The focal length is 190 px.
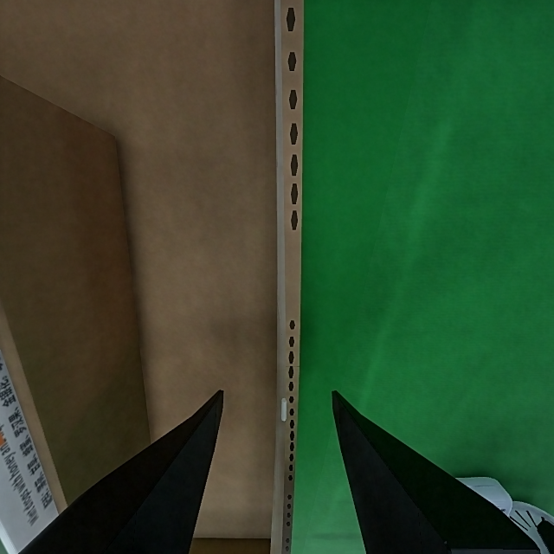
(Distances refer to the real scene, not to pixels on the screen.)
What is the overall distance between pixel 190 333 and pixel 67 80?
0.475 ft

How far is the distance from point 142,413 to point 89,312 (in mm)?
96

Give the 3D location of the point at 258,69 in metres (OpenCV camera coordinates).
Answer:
(-0.009, -0.098, 0.090)

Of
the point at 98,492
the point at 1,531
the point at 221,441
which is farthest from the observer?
the point at 221,441

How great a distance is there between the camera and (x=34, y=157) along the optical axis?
66 millimetres

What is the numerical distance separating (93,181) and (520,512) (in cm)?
42.2

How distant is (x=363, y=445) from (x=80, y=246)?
147mm

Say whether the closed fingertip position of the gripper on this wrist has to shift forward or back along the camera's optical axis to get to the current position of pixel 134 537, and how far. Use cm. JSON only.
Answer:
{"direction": "back", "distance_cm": 6.8}

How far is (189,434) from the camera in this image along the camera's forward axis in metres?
0.08

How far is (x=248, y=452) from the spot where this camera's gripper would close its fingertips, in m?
0.08

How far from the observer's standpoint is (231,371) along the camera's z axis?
13.8 cm

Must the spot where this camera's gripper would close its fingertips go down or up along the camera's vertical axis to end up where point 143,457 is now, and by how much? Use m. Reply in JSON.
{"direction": "up", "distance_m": 0.021}

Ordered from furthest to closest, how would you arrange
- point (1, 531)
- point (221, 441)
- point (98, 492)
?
point (221, 441) → point (1, 531) → point (98, 492)

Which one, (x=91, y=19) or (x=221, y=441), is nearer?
(x=91, y=19)

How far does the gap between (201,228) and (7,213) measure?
66 mm

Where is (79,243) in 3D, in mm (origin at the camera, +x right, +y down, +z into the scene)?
(-86, -15, 83)

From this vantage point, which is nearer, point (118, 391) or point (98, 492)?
point (98, 492)

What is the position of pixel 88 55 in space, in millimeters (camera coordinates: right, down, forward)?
(-88, -104, 89)

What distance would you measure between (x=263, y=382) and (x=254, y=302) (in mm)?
64

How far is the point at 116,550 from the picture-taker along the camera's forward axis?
4.4cm

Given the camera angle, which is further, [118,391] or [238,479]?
[238,479]

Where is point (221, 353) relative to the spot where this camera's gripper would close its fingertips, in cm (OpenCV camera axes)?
(-4.0, -3.0, 1.7)

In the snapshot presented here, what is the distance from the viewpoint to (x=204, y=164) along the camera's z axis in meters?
0.10

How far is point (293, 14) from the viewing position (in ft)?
0.12

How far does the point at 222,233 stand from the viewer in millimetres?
111

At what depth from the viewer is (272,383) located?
0.14m

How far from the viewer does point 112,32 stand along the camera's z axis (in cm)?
8.7
